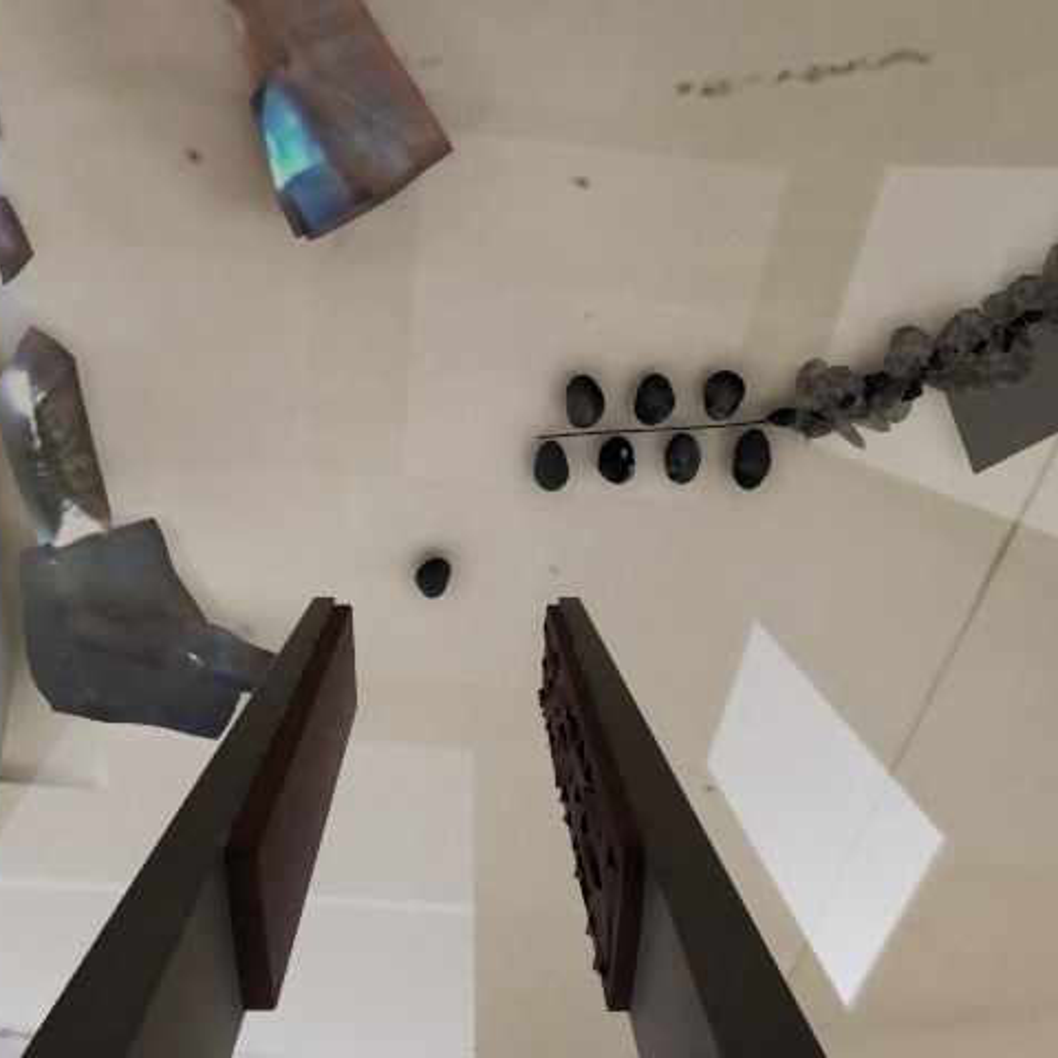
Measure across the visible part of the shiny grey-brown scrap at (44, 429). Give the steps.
True size ~ 7.2 cm
Edges: (23, 337), (70, 539)
Apparent size = sqrt((70 - 23)**2 + (539 - 337)**2) = 207 px
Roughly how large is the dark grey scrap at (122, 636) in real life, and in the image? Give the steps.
True size ~ 10.0 cm
Edges: (40, 544), (216, 740)
Apparent size = sqrt((216 - 40)**2 + (740 - 544)**2) = 263 px
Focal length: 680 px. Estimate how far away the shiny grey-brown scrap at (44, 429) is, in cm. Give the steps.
Depth = focal length * true size / apparent size = 680 * 7.2 / 207 = 23.7 cm
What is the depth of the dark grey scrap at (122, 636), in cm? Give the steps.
Depth = focal length * true size / apparent size = 680 * 10.0 / 263 = 25.9 cm
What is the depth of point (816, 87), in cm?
19.1
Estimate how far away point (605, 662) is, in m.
0.09
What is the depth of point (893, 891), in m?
0.34
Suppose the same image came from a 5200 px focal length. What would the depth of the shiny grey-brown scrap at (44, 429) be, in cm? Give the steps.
Depth = focal length * true size / apparent size = 5200 * 7.2 / 207 = 180.9 cm
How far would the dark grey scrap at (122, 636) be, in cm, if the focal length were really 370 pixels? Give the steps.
Depth = focal length * true size / apparent size = 370 * 10.0 / 263 = 14.1 cm
